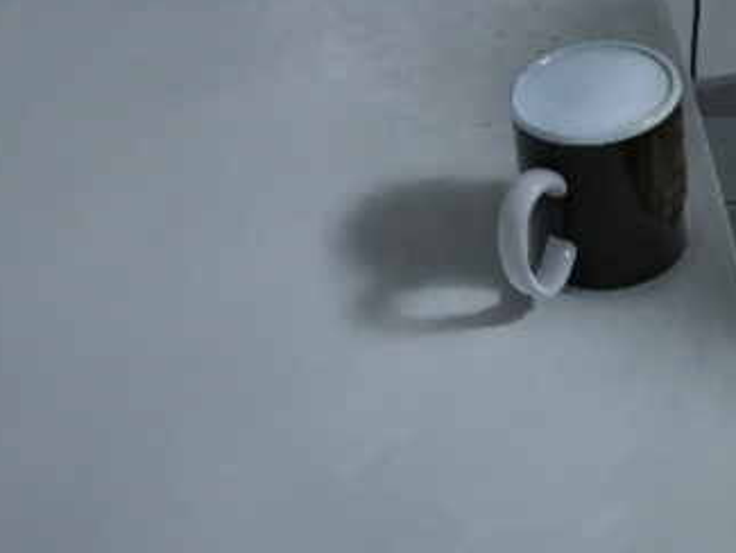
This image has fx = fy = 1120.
Along the camera's viewing axis, the dark brown mug @ column 628, row 177 is 53.7cm out.
The extra depth of the surface at column 497, row 55 over the surface at column 383, row 298 is 15.3cm.
From the lens, the surface at column 343, row 295 is about 63.1cm away.
Along the camera's viewing axis, the surface at column 137, row 420 is 59.5cm out.
When the surface at column 361, row 264 and the surface at column 651, row 334 are compared by camera distance, the farther is the surface at column 361, row 264.
The range from the camera to the surface at column 204, row 445 is 57.2cm.
